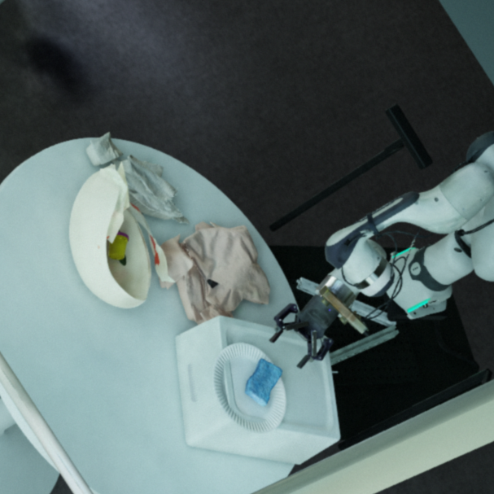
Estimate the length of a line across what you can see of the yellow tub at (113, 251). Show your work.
Physical size: about 6.9 cm
Edges: (114, 259), (121, 231)
Size in pixels = sqrt((121 - 114)^2 + (259 - 231)^2) = 29 px
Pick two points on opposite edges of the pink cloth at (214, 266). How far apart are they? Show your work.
Physical size: about 24.7 cm
Edges: (197, 223), (232, 310)
Size in pixels = sqrt((232 - 197)^2 + (310 - 223)^2) = 94 px
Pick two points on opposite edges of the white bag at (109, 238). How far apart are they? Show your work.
Physical size: about 31.7 cm
Edges: (84, 183), (140, 304)
Size in pixels = sqrt((140 - 84)^2 + (304 - 183)^2) = 133 px
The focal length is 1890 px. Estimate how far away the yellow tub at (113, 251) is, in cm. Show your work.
Depth = focal length * physical size / size in pixels = 1890 * 6.9 / 29 = 449.7 cm
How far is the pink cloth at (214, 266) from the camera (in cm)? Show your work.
Depth = focal length * physical size / size in pixels = 1890 * 24.7 / 94 = 496.6 cm
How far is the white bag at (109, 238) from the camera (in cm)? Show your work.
Depth = focal length * physical size / size in pixels = 1890 * 31.7 / 133 = 450.5 cm
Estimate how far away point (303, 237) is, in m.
6.206
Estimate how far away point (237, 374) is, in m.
4.452
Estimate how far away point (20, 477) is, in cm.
506.8
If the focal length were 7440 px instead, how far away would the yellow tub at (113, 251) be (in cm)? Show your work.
Depth = focal length * physical size / size in pixels = 7440 * 6.9 / 29 = 1770.2 cm
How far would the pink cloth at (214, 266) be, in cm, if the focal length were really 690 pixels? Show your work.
Depth = focal length * physical size / size in pixels = 690 * 24.7 / 94 = 181.3 cm
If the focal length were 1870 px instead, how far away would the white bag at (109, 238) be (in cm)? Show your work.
Depth = focal length * physical size / size in pixels = 1870 * 31.7 / 133 = 445.7 cm
